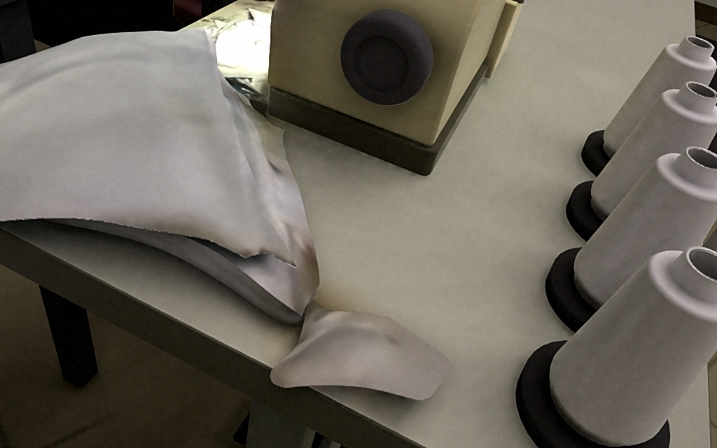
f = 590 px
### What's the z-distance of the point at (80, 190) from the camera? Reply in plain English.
Roughly 35.3cm from the viewpoint.

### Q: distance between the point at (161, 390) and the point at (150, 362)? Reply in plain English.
6.8cm or so.

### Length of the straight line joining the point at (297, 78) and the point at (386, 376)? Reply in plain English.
Straight line: 27.5cm.

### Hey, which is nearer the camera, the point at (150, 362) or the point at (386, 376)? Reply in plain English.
The point at (386, 376) is nearer the lens.

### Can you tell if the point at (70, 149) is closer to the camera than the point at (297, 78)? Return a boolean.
True

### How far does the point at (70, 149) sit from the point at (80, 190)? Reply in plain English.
Roughly 4.0cm.

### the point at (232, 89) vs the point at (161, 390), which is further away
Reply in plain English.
I think the point at (161, 390).

